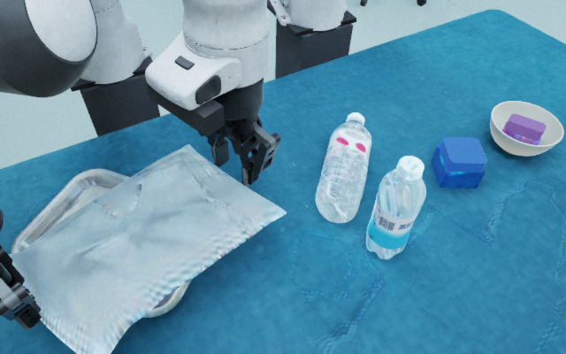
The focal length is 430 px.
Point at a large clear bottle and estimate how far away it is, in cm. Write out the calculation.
Pixel: (339, 208)
Opposite edges: (323, 165), (366, 177)
Size in pixels = √((366 - 323)² + (177 - 165)²) = 45 px
Physical size ≈ 6.9 cm
Depth = focal length × physical size / size in pixels = 430 × 6.9 / 45 = 65.9 cm
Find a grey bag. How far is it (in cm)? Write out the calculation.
Pixel: (119, 270)
Opposite edges: (39, 319), (224, 172)
Size in pixels = √((224 - 39)² + (319 - 172)²) = 236 px
Physical size ≈ 26.3 cm
Depth = focal length × physical size / size in pixels = 430 × 26.3 / 236 = 47.9 cm
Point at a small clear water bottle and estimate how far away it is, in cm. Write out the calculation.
Pixel: (390, 220)
Opposite edges: (373, 209), (413, 221)
Size in pixels = √((413 - 373)² + (221 - 209)²) = 42 px
Physical size ≈ 5.3 cm
Depth = focal length × physical size / size in pixels = 430 × 5.3 / 42 = 54.3 cm
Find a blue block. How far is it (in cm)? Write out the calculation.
Pixel: (455, 167)
Opposite edges: (431, 162), (486, 162)
Size in pixels = 486 - 431 = 55 px
Physical size ≈ 9.1 cm
Depth = focal length × physical size / size in pixels = 430 × 9.1 / 55 = 71.1 cm
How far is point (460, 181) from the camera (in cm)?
70.3
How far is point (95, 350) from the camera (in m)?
0.403
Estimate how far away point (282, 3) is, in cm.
108.2
